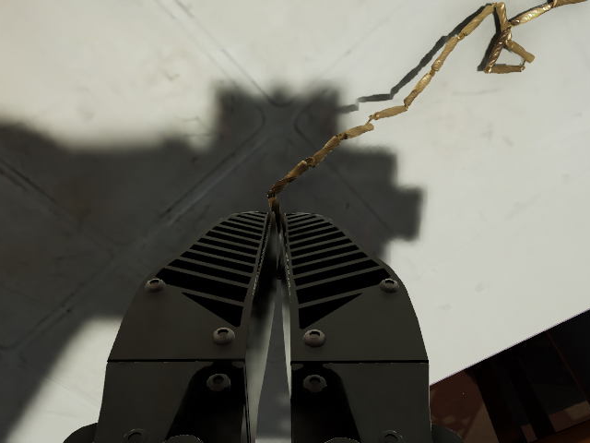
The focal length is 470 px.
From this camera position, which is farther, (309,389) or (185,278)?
(185,278)

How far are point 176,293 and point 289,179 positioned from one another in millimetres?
47

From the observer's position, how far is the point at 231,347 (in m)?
0.08

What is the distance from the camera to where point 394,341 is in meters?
0.08

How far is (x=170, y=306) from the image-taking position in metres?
0.09

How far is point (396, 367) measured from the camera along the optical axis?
7.4 cm

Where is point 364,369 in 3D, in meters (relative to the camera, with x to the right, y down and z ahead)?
(0.011, 0.023, 0.073)

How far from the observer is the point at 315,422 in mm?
74

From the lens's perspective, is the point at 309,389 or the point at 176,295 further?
the point at 176,295

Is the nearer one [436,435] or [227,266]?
[436,435]

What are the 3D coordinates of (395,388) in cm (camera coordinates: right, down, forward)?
(1.5, 2.5, 7.0)

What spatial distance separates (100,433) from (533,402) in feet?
3.92

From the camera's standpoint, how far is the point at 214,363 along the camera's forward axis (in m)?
0.07

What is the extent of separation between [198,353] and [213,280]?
0.070 ft

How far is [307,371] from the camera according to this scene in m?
0.08

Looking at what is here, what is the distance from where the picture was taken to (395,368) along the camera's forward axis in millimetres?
74

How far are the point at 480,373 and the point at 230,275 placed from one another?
2.918 ft
